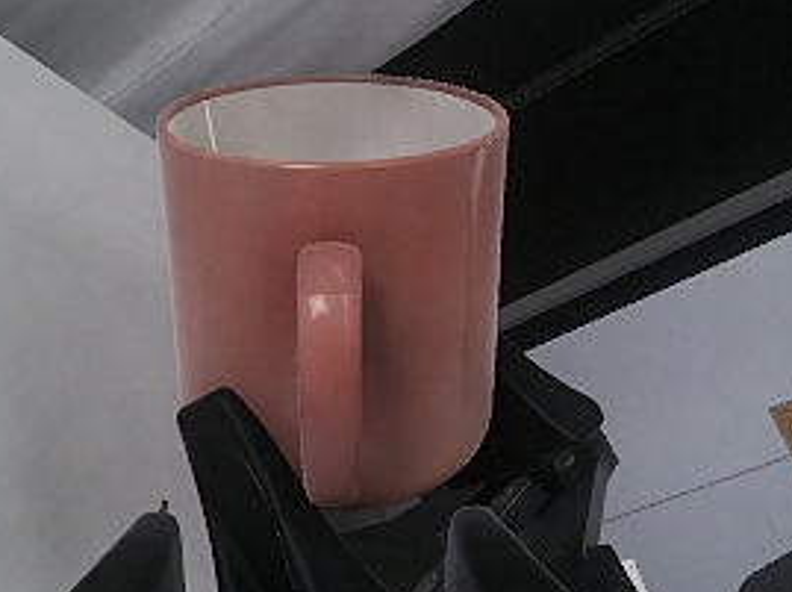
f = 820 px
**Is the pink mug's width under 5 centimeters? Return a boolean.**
False

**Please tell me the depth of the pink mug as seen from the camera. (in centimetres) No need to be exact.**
17

